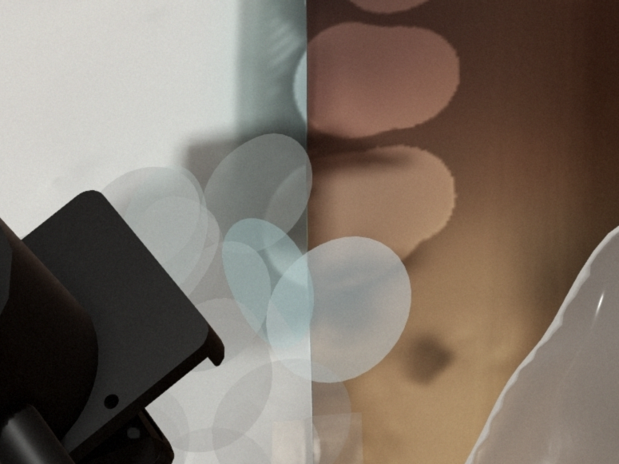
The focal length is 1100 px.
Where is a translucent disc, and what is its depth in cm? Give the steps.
Pixel: (376, 295)
Edge pixels: (293, 373), (388, 247)
Span in pixels = √((388 - 293)² + (373 - 247)²) = 158 px
Actual span ≈ 6.5 cm
Depth = focal length × actual span / span in pixels = 1100 × 6.5 / 158 = 45.3 cm
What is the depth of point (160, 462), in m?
0.29
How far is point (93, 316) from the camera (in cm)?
28.6
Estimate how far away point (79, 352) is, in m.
0.27
